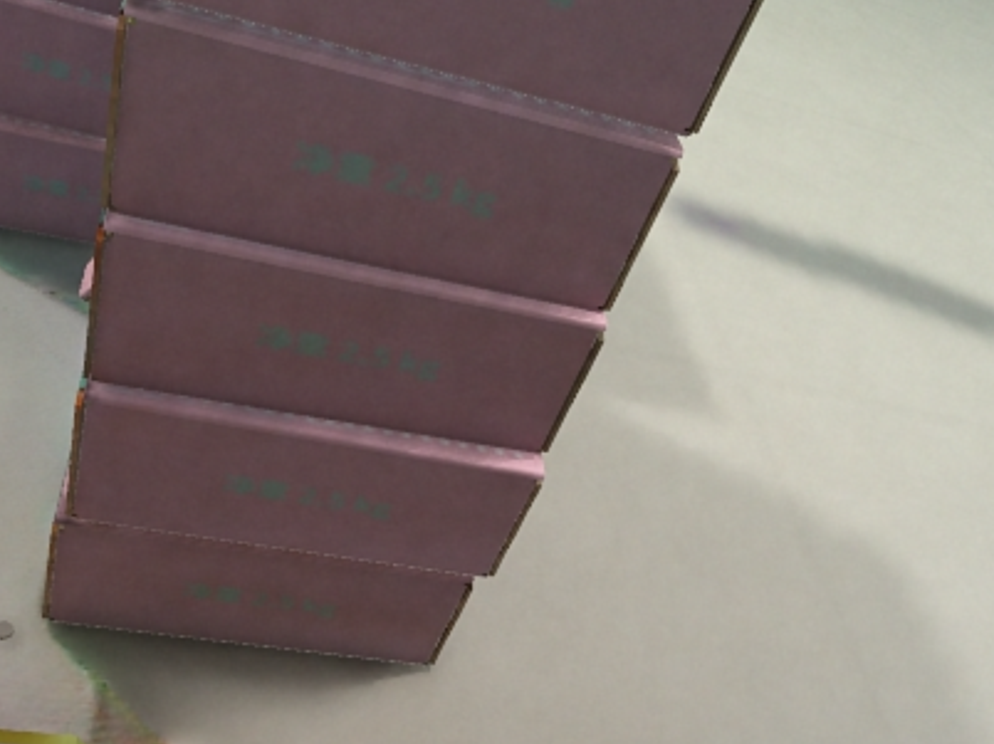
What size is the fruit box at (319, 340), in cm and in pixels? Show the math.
Physical size: about 24.9 cm
Edges: (91, 292), (575, 394)
Size in the image = sqrt((575 - 91)^2 + (394 - 292)^2) = 495 px
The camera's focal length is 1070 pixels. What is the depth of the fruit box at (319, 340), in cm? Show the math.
Depth = focal length * physical size / size in the image = 1070 * 24.9 / 495 = 53.8 cm
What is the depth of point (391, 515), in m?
0.608
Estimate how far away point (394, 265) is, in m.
0.515
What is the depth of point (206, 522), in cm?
59.9
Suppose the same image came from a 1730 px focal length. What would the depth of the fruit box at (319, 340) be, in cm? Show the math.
Depth = focal length * physical size / size in the image = 1730 * 24.9 / 495 = 87.0 cm
